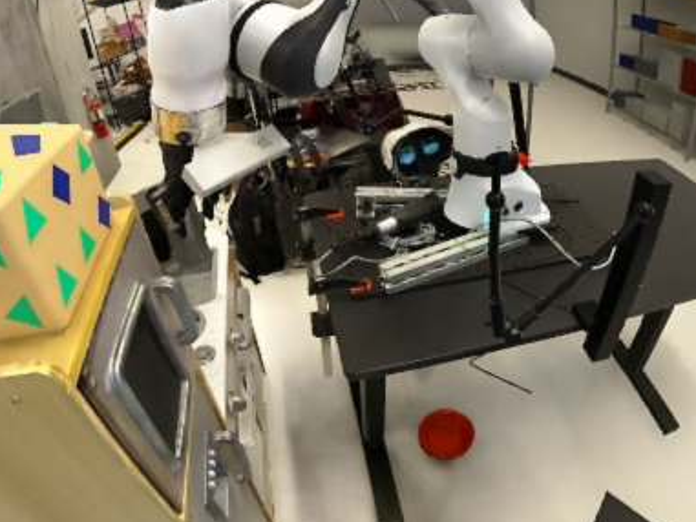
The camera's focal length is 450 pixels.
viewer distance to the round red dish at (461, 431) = 1.285 meters
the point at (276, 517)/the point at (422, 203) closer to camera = the point at (422, 203)
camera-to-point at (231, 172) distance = 0.463 meters
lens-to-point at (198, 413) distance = 0.591 meters
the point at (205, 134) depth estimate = 0.471 meters
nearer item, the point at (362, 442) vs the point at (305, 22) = the point at (305, 22)
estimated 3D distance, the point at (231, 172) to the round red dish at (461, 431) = 1.136 meters
